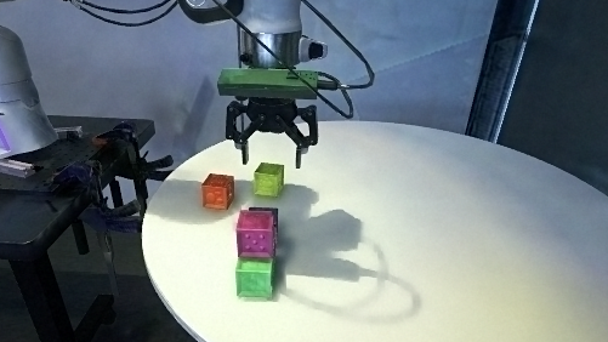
In terms of distance to the camera, which is greater: the pink building block at pixel (259, 243) or the lime green building block at pixel (272, 181)?
Answer:
The lime green building block is deeper.
Figure out whether the surface at (562, 313) or the red-orange building block at pixel (221, 186) is nearer the camera.
Answer:
Closer: the surface at (562, 313)
How much distance separates the camera from the surface at (151, 216)? No need to be exact.
Answer:
That's 32 inches.
How far apart are the pink building block at pixel (259, 243) and the lime green building block at pixel (272, 181) in real space, point to point? No need to be exact.
Answer:
11 inches
Quick one: depth of the surface at (392, 137)? No need to be exact.
Answer:
Roughly 48 inches from the viewpoint.
How far away does the surface at (398, 183) sit from the point where this was shot? No need to be exact.
Answer:
Depth: 38 inches.
How big is the depth gap between the surface at (425, 49) and the surface at (245, 214)? No need to be exact.
Answer:
Estimated 43 inches.
